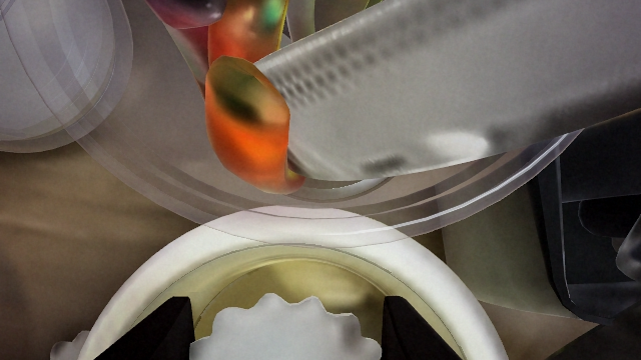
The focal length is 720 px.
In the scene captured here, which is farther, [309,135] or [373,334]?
[373,334]

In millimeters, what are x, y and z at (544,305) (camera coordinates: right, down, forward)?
(37, 21, 118)

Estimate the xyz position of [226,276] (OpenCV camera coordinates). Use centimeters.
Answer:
(-2.2, 2.3, 16.8)

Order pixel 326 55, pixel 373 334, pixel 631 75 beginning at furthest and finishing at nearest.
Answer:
pixel 373 334 → pixel 326 55 → pixel 631 75

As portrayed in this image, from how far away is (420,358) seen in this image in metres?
0.084

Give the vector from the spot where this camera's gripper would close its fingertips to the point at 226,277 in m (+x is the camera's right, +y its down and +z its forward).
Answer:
(-0.017, 0.000, 0.057)

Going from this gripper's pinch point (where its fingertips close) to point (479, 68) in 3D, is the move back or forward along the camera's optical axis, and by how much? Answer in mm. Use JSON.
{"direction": "back", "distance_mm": 27}

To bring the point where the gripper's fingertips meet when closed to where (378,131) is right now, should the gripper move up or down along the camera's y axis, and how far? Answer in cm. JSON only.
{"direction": "up", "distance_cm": 3.1}

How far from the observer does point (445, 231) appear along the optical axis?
0.628 feet

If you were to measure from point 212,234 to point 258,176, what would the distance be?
1.9 cm

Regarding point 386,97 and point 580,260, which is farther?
point 580,260

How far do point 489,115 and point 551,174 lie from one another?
2.1 cm

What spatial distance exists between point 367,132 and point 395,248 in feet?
0.090

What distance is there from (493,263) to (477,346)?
0.022 meters

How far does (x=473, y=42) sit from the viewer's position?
0.086m

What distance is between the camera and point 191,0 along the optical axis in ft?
0.390

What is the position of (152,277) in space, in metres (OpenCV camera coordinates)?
(-0.029, 0.017, 0.123)

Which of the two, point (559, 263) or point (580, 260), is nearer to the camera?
point (559, 263)

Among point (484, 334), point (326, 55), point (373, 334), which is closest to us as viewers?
point (326, 55)

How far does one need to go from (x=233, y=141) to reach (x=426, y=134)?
0.044m

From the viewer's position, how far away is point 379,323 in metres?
0.188

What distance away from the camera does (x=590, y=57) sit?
80mm

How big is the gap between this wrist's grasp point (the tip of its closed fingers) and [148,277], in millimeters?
27

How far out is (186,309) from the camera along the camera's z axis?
0.351ft

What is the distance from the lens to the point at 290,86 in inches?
4.42

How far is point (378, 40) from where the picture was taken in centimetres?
9.3

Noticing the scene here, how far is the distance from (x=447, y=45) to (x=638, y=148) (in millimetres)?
68
